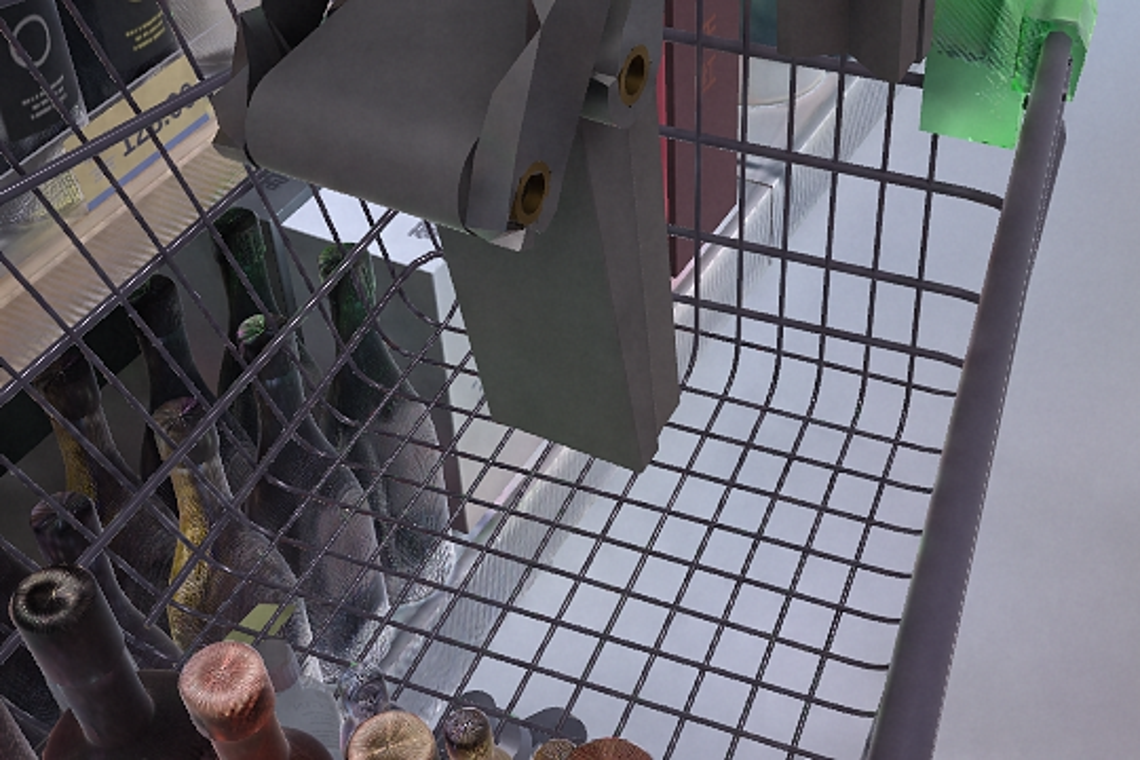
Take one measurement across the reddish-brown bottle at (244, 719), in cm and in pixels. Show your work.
Actual size ≈ 2.4 cm
Edges: (212, 743), (276, 697)
Size in the image = sqrt((276 - 212)^2 + (743 - 697)^2) = 79 px
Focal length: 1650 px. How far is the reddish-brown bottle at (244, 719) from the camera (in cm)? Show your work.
Depth = focal length * actual size / size in the image = 1650 * 2.4 / 79 = 50.1 cm
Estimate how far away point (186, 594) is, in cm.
101.0
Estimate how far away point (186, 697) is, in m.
0.520
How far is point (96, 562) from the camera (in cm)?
90.6
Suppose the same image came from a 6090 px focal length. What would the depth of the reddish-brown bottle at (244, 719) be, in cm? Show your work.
Depth = focal length * actual size / size in the image = 6090 * 2.4 / 79 = 185.0 cm
